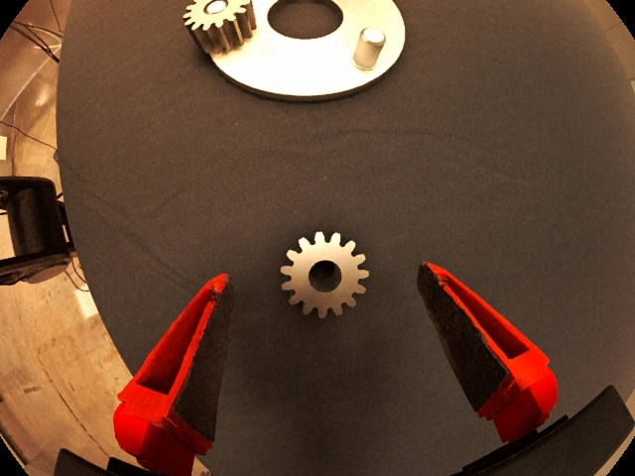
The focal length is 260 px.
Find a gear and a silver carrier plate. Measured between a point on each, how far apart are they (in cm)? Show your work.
Gear: at (331, 287), depth ~ 12.5 cm
Silver carrier plate: at (305, 70), depth ~ 12.9 cm
Offset in the image plane ~ 12.3 cm
Depth offset = 12.9 - 12.5 = 0.4 cm
Total distance = sqrt(offset in the image plane**2 + depth offset**2) = sqrt(12.3**2 + 0.4**2) = 12.3 cm
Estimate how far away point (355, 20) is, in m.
0.13
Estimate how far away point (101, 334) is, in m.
1.01
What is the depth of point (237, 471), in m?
0.15
